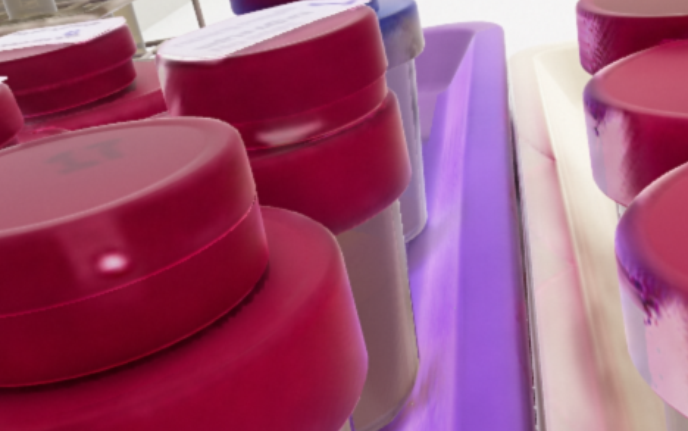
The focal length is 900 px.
**What's the range from the camera to the spot at pixel <159, 414>?
1. 4.9 cm
2. 8.0 cm**
2. 8.0 cm

**Where along the depth axis is the spot at pixel <13, 316>, counting from the camera?
1. 8.3 cm
2. 23.5 cm
3. 39.5 cm
4. 14.0 cm**
1. 8.3 cm

**I'd like the distance from the camera to the spot at pixel <138, 314>.
1. 8.5 cm
2. 12.4 cm**
1. 8.5 cm

**Between the spot at pixel <543, 127> and the spot at pixel <243, 334>, which is at greater depth?
1. the spot at pixel <243, 334>
2. the spot at pixel <543, 127>**
2. the spot at pixel <543, 127>

**Let me know the depth of the spot at pixel <221, 44>.
1. 105.5 cm
2. 28.2 cm
3. 14.6 cm
4. 54.6 cm**
3. 14.6 cm

**How far back from the lens is the spot at pixel <559, 350>?
1. 28.2 cm
2. 14.1 cm
3. 7.0 cm
4. 56.7 cm**
2. 14.1 cm

**what is distance between the spot at pixel <159, 414> and the spot at pixel <13, 316>**
1.6 cm.

**In the actual world, the spot at pixel <543, 127> is how far from the spot at pixel <559, 350>?
1. 6.6 cm
2. 11.5 cm**
2. 11.5 cm

